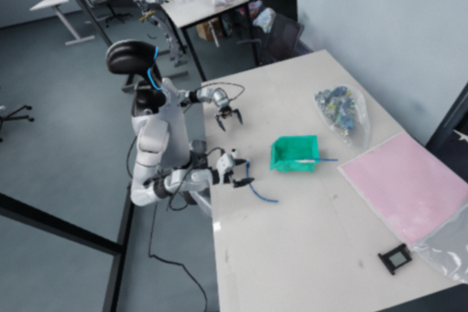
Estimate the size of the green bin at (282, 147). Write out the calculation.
Actual size ≈ 17.9 cm
Edge pixels: (271, 154), (318, 154)
Apparent size = 318 − 271 = 47 px
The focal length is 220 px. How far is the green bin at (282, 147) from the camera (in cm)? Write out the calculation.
Depth = focal length × actual size ÷ apparent size = 220 × 17.9 ÷ 47 = 83.8 cm
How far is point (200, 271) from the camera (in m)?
1.333
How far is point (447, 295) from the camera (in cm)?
106.2
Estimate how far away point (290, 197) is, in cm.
74.9
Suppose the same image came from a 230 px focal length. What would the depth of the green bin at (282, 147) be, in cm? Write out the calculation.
Depth = focal length × actual size ÷ apparent size = 230 × 17.9 ÷ 47 = 87.6 cm
